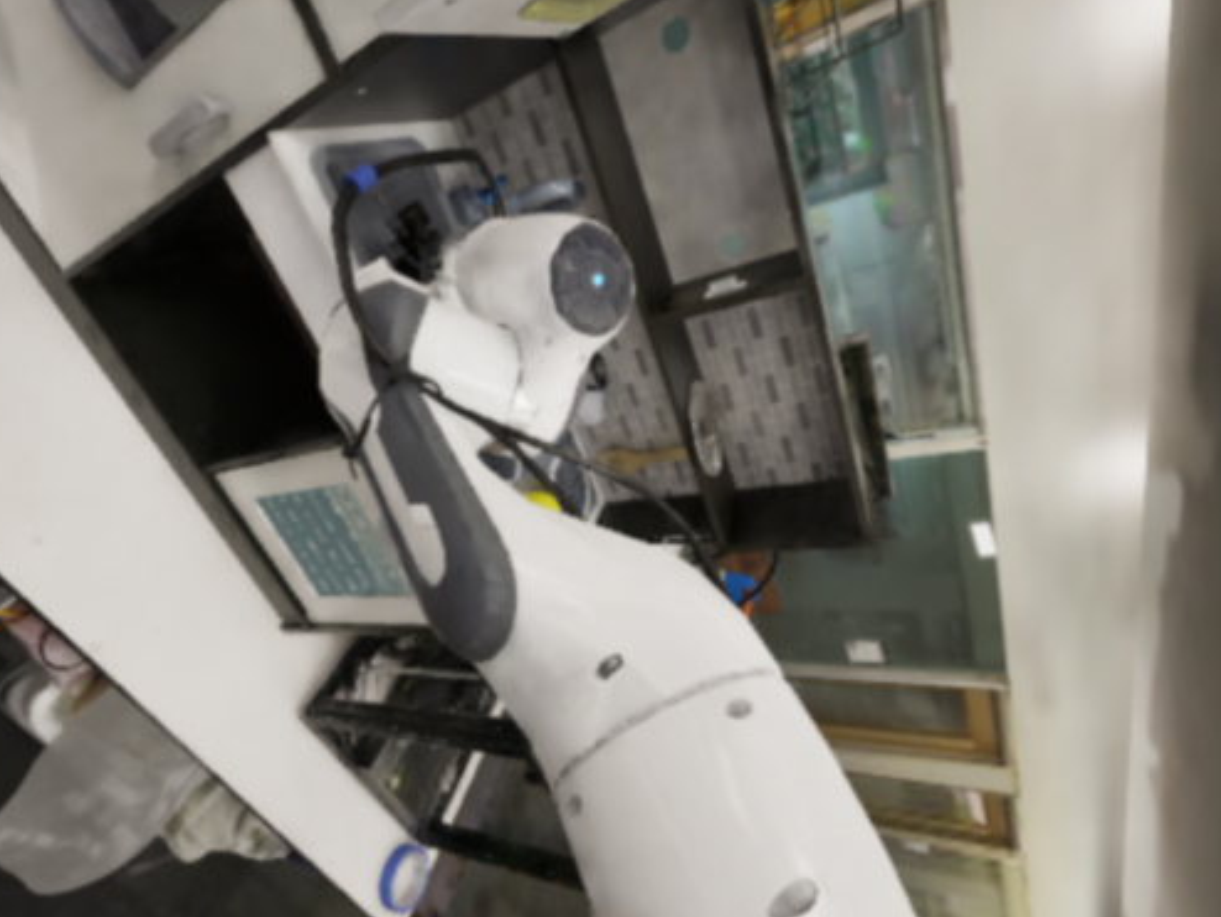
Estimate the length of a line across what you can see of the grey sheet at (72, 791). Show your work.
Real size ≈ 20.2 cm
Endpoints: (37, 759), (139, 852)
Size in the image = √((139 − 37)² + (852 − 759)²) = 138 px
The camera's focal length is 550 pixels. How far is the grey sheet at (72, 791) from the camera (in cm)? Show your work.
Depth = focal length × real size ÷ size in the image = 550 × 20.2 ÷ 138 = 80.5 cm
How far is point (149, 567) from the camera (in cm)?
78.9
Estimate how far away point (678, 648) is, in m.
0.215
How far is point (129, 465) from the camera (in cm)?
78.8
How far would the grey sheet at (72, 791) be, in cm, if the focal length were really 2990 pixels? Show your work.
Depth = focal length × real size ÷ size in the image = 2990 × 20.2 ÷ 138 = 437.7 cm
